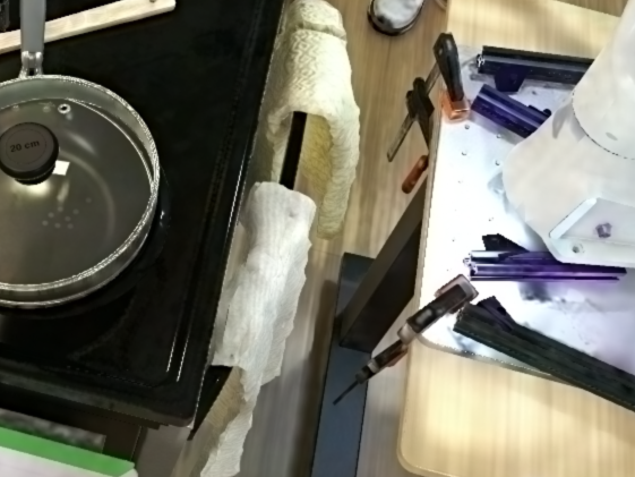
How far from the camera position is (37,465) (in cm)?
83.5

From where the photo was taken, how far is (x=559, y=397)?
1.103m

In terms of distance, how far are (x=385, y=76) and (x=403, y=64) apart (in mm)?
63

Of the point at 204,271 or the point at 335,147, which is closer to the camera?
the point at 204,271

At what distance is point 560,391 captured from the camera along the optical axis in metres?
1.107

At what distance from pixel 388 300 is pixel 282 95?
2.046 ft

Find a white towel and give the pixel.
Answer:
(245, 314)

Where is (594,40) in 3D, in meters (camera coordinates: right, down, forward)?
(0.361, -0.261, 1.383)

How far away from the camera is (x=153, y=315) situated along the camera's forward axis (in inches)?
34.61

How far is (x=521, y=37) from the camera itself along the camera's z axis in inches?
53.35

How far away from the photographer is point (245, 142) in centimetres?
98.6

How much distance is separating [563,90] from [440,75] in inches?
5.96

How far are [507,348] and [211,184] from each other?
0.363 metres

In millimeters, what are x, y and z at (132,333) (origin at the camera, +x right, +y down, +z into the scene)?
(-157, 81, 866)

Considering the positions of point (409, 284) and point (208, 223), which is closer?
point (208, 223)

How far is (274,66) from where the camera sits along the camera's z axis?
127.3cm

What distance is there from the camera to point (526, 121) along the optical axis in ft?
4.039
